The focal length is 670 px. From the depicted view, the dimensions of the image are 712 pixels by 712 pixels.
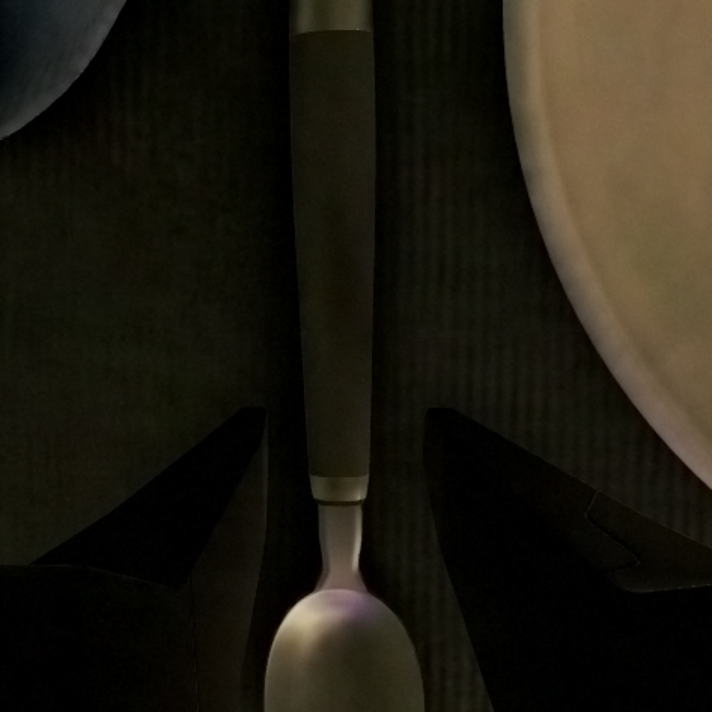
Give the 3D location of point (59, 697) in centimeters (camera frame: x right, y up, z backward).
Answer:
(-1.8, -2.0, -3.9)

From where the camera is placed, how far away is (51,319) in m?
0.12

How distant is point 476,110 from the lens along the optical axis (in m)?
0.12

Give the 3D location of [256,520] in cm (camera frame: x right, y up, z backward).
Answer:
(-1.5, -2.2, -9.4)

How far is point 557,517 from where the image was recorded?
0.244 ft

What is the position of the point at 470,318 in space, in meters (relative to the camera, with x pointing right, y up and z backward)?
(0.020, 0.008, -0.129)

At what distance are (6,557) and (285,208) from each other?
88mm

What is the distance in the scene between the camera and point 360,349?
0.386ft

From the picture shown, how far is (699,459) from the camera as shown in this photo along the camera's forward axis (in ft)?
0.36

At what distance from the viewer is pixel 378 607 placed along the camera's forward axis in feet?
0.42

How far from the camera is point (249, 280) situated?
0.12 meters

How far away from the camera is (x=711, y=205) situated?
119mm

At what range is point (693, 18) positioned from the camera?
0.376ft
